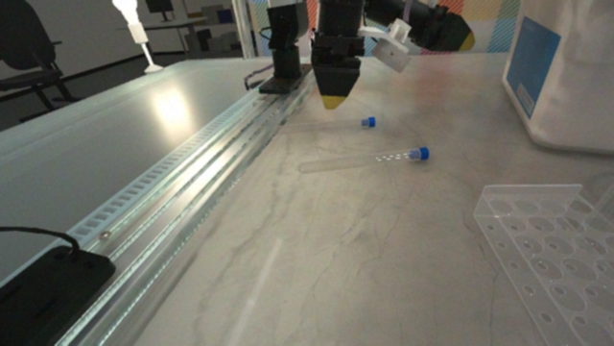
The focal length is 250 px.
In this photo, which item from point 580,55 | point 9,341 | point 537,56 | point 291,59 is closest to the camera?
point 9,341

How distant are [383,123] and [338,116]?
0.08 m

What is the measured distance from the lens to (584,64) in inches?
10.02

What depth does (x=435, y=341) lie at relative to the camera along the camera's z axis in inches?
6.44

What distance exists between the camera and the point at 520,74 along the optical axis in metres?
0.40

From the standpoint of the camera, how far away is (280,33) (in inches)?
20.33

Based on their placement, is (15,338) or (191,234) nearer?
(15,338)

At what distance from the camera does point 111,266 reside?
21.1 centimetres

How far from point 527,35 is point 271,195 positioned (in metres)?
0.46

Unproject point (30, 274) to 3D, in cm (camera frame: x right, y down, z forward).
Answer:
(-22.4, 8.2, 20.6)

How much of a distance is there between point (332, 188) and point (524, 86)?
1.111 feet

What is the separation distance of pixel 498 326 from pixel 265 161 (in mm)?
286

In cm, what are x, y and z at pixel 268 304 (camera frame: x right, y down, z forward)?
(-2.9, 9.9, 19.3)

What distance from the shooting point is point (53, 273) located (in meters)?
0.20

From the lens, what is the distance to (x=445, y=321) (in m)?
0.17

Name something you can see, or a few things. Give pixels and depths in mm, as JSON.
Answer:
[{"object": "clear test tube rack", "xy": [497, 207], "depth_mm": 232}]

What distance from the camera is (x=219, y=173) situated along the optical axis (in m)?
0.35

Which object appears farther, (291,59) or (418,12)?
(291,59)
